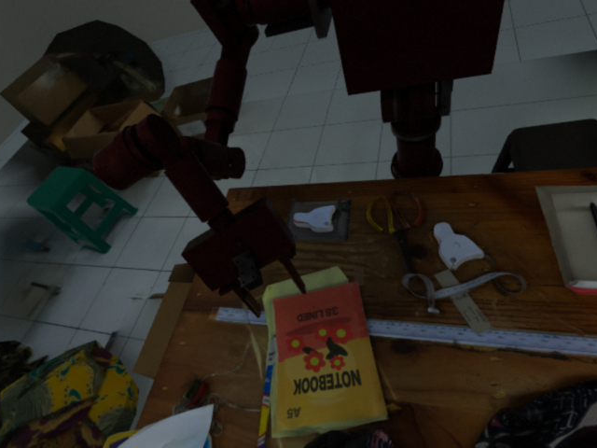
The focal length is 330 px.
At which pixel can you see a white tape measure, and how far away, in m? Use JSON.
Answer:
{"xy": [464, 248], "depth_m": 0.563}

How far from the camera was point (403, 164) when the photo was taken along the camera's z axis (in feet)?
3.180

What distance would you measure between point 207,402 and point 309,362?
0.603 ft

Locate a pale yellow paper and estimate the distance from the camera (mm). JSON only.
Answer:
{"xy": [330, 274], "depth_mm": 619}

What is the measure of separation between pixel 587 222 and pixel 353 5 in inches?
21.26

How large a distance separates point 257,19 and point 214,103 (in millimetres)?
195

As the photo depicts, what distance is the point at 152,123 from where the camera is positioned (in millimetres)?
406

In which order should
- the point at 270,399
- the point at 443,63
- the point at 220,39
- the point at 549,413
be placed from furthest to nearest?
the point at 220,39
the point at 443,63
the point at 270,399
the point at 549,413

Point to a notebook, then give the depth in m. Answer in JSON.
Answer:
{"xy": [328, 360], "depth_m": 0.527}

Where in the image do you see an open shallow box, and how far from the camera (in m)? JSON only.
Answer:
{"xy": [568, 231], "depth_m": 0.551}

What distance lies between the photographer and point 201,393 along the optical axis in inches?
21.67

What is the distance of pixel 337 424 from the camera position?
1.558 ft

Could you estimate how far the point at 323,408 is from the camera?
19.33 inches

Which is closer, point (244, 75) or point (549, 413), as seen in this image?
point (549, 413)

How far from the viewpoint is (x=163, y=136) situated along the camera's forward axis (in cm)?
41.4

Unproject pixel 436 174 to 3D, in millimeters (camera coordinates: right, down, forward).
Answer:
(392, -142, 971)

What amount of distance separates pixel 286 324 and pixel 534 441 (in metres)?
0.354

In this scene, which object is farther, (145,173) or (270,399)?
(270,399)

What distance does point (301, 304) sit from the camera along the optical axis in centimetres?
59.4

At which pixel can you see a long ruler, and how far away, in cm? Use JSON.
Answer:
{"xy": [501, 340], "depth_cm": 48.7}

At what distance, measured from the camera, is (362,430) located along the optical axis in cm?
44.8

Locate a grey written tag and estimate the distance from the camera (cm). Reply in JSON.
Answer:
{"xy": [471, 315], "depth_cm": 51.5}

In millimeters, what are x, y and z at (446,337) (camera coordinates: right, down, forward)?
(220, 170, 508)
